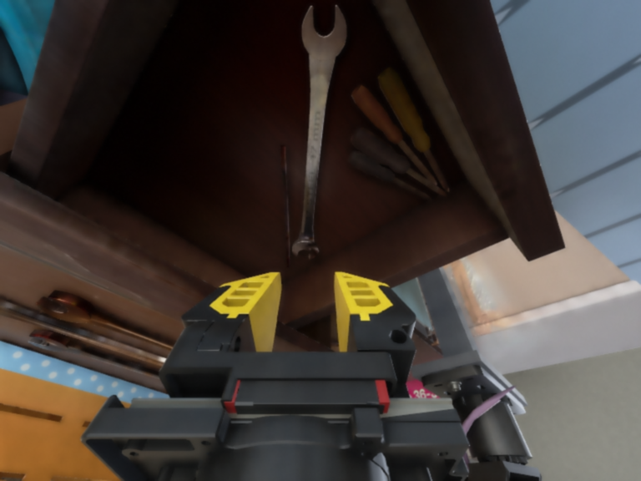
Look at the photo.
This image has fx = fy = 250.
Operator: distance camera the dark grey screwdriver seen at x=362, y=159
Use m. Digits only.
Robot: 0.254
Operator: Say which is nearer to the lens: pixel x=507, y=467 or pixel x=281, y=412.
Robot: pixel x=281, y=412
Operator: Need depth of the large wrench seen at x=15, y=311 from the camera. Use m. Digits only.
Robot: 0.212
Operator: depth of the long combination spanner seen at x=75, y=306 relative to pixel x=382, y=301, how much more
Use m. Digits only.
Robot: 0.093
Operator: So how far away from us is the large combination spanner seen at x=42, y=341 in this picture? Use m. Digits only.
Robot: 0.258
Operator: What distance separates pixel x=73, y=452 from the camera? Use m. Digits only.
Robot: 0.278
